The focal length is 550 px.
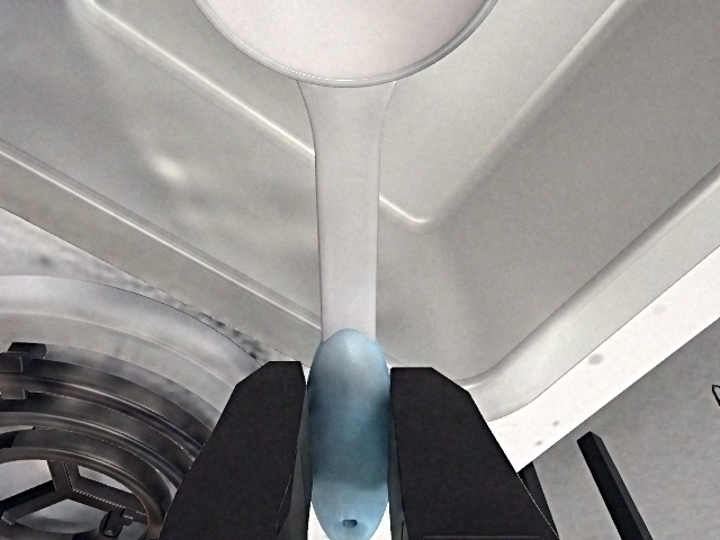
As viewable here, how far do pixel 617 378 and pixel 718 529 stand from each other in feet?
4.578

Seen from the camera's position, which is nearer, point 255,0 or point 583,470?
point 255,0

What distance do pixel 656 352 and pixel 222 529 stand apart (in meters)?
0.131

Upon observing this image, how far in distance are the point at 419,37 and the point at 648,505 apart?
136.5cm

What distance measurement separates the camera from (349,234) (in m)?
0.082

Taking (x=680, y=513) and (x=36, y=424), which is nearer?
(x=36, y=424)

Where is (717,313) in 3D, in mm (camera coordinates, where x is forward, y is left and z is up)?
(146, -94, -11)

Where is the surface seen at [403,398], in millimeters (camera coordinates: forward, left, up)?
(91, -7, -21)

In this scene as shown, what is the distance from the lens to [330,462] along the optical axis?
10.0 centimetres

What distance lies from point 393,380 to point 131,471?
0.291 feet

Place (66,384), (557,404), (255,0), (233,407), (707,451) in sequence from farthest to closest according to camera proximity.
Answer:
(707,451), (557,404), (66,384), (233,407), (255,0)

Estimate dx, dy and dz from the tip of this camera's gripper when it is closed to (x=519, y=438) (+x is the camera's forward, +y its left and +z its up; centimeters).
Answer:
(6.4, -5.1, -2.6)

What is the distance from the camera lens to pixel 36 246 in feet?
0.427

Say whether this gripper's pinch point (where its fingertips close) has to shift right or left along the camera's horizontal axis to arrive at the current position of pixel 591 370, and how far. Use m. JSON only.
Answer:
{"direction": "right", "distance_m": 0.067}

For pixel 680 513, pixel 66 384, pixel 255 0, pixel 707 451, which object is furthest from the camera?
pixel 680 513

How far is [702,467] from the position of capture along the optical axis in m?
1.110

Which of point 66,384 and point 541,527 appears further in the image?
point 66,384

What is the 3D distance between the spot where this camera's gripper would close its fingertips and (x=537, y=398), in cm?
7.8

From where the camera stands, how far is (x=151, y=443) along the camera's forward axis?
0.142 metres

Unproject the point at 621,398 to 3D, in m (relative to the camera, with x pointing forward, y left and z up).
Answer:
(1.004, -0.476, -0.234)

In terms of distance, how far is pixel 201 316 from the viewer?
142mm

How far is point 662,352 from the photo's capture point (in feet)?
0.501

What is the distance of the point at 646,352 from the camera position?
0.500 ft

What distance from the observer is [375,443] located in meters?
0.098

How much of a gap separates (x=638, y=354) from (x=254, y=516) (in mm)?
124

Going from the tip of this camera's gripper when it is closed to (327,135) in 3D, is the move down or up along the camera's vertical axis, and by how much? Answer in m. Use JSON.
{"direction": "up", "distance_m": 0.044}
